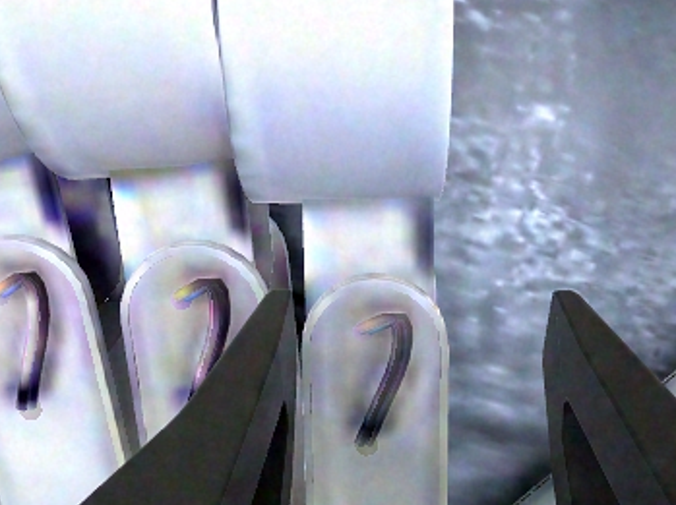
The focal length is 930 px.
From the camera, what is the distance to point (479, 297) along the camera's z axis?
0.649 ft

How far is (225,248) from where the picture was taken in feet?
0.50

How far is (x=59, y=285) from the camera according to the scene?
154 mm

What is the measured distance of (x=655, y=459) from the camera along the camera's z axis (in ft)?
0.28

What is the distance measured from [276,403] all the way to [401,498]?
0.198ft

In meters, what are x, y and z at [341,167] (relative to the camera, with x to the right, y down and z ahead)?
(0.001, -0.013, 0.140)

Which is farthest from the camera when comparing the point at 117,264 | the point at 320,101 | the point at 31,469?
the point at 117,264

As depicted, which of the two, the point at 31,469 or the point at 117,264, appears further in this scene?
the point at 117,264

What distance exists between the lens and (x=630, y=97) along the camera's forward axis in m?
0.19

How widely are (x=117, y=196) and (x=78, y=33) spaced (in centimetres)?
3.2

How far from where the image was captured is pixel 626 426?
0.295 feet

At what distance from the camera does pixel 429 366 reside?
0.505ft

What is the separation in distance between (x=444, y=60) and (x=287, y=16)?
0.073ft

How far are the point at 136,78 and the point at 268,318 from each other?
0.139ft

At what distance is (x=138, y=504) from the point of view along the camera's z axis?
80mm

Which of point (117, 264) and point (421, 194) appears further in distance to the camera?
point (117, 264)

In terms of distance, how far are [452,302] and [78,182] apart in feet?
0.26

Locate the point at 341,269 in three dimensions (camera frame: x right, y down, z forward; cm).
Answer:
(0.1, 0.3, 15.4)

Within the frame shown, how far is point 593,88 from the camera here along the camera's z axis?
0.622 feet

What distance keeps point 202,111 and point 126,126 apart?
0.039ft

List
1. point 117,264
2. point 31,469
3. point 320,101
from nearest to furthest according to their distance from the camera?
point 320,101 → point 31,469 → point 117,264

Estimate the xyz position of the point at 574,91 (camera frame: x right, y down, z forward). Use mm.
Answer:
(49, -33, 190)
